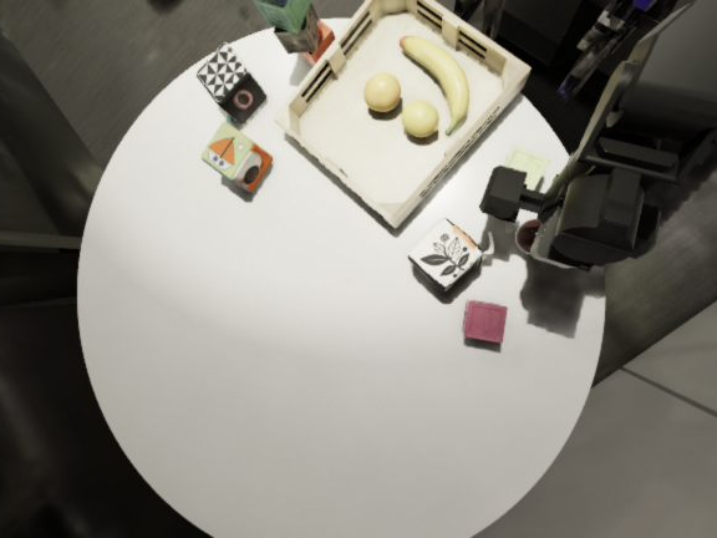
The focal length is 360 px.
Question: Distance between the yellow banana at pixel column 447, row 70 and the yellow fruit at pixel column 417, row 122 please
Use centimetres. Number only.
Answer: 9.4

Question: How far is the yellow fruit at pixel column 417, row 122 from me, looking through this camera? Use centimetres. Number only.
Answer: 55.4

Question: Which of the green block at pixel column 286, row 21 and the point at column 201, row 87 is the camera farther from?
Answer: point at column 201, row 87

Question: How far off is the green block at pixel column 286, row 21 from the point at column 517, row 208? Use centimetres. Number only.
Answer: 42.2

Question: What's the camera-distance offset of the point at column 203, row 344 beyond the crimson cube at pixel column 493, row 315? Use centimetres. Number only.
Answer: 16.0

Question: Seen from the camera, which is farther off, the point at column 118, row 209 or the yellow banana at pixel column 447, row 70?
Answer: point at column 118, row 209

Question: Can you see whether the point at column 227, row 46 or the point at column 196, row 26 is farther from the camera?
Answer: point at column 196, row 26

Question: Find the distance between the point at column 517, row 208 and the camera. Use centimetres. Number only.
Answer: 43.9

